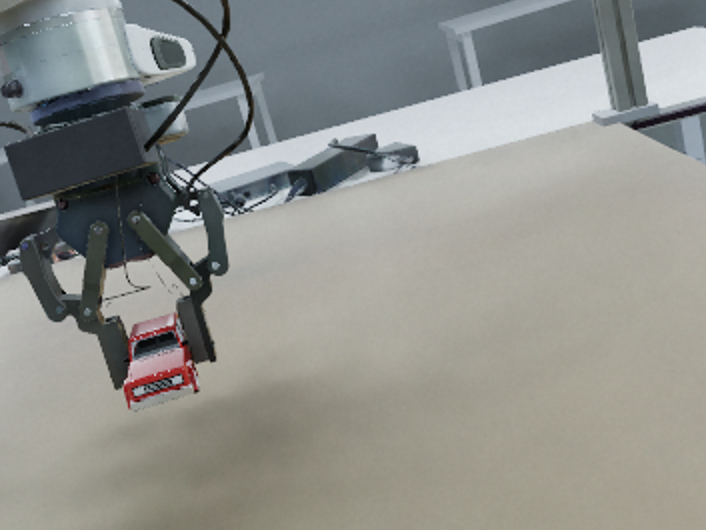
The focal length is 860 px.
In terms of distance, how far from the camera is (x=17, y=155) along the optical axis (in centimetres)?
51.0

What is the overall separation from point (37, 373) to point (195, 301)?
1.075ft

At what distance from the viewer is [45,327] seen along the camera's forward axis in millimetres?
988

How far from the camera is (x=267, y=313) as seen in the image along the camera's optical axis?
2.706 ft

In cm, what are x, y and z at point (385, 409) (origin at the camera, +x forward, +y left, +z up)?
(57.4, -2.1, -9.5)

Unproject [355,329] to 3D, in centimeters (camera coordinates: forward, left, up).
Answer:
(72.5, -0.1, -5.4)

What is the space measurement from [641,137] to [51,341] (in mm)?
743

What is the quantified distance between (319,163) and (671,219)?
0.663 meters

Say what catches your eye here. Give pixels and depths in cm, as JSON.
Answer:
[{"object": "red toy car", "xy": [159, 351], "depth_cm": 58.0}]

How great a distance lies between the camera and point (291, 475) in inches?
20.60

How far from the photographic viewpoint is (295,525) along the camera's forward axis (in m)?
0.471

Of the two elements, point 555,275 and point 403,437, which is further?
point 555,275

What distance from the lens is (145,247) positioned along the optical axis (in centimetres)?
57.9

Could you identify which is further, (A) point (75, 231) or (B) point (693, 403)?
(A) point (75, 231)

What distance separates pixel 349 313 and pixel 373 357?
4.35 inches

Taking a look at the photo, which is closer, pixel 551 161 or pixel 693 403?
pixel 693 403

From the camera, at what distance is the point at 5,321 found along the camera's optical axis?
1064 millimetres

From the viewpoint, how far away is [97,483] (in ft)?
1.897
